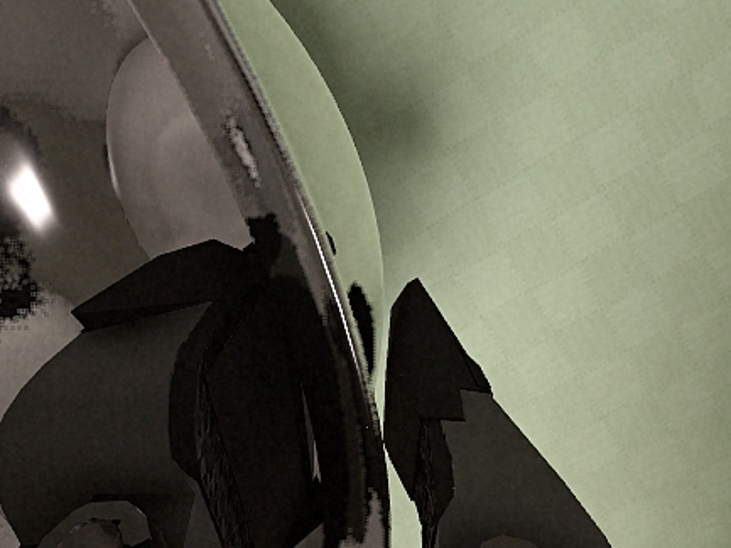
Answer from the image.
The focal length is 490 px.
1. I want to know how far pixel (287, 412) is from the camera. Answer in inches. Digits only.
3.0
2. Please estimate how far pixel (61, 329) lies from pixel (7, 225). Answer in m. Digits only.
0.043
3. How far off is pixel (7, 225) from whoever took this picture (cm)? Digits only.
18.3
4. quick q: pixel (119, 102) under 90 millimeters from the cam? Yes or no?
no
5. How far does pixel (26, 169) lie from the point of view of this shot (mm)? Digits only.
179
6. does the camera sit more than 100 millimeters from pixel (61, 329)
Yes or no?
yes
